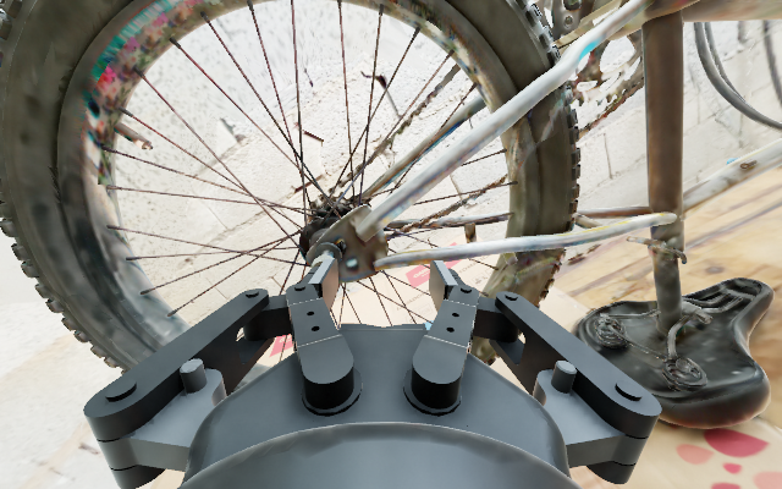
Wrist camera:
- Figure out whether the upside-down bicycle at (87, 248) lies left or right of the hand.
- Left.
- Figure out whether the spot at (97, 6) lies left or right of the hand.
- Left.
- Figure out whether the spot at (687, 383) lies left or right of the hand.
- Right.
- Figure out whether the spot at (725, 10) lies left or right of the hand.
- Right.
- What forward distance along the approach axis separates the fingertips from the upside-down bicycle?
- About 2.2 inches.
- How far must you still advance to be level with the spot at (687, 383)?
- About 3.1 inches.
- How far forward, along the gripper's axis, is the spot at (725, 10) from the tips of the jaws?
- About 5.0 inches.
